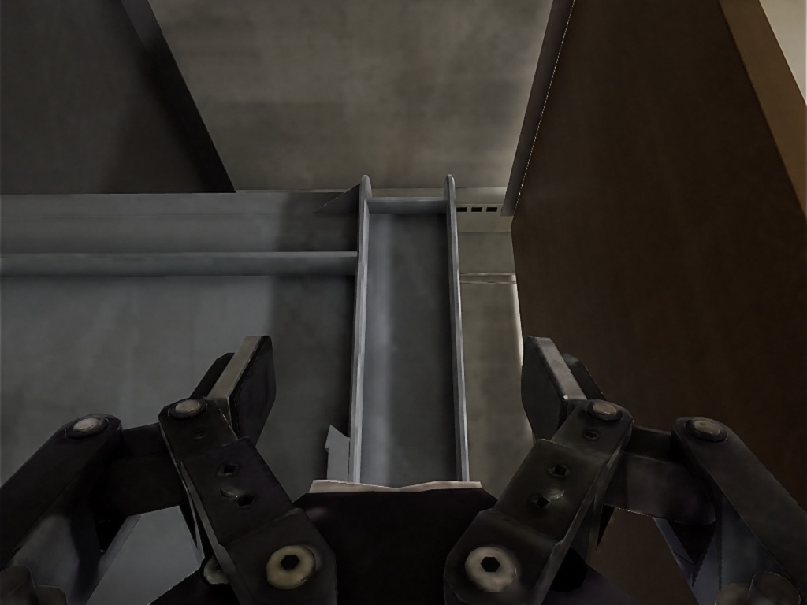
- Give me the range from the camera to the spot at pixel (143, 283).
(A) 44.1 cm
(B) 25.7 cm
- B
- Give me the range from the camera to the spot at pixel (608, 378).
(A) 198.8 cm
(B) 47.9 cm
(C) 97.6 cm
(D) 23.5 cm
- B
- Give me the range from the camera to the spot at pixel (375, 298).
(A) 24.6 cm
(B) 12.8 cm
(C) 47.1 cm
- A
- With depth held fixed, what translation aligns the gripper with the spot at pixel (608, 378)?
(A) 18.2 cm right, then 16.2 cm up
(B) 18.2 cm right, then 16.2 cm down
(C) 18.2 cm left, then 16.2 cm up
(D) 18.2 cm left, then 16.2 cm down
- B
- I need to line up with the spot at pixel (375, 298). How far sideways?
- 1.1 cm left.
- Give the horizontal offset in the image from the fingertips to the spot at pixel (143, 283).
(A) 12.1 cm left
(B) 12.1 cm right
- A
